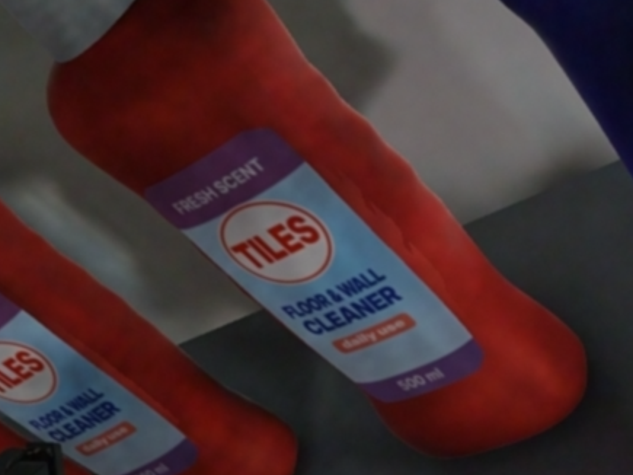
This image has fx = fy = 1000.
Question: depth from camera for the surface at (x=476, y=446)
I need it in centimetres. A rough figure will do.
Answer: 38

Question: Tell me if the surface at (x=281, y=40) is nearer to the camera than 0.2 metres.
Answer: No

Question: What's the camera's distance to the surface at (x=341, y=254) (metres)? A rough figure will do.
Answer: 0.33

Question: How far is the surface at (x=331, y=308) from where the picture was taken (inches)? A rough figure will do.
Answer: 14

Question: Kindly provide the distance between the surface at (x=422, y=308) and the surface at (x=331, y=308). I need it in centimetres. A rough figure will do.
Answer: 3

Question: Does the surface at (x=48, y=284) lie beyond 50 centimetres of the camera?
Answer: No

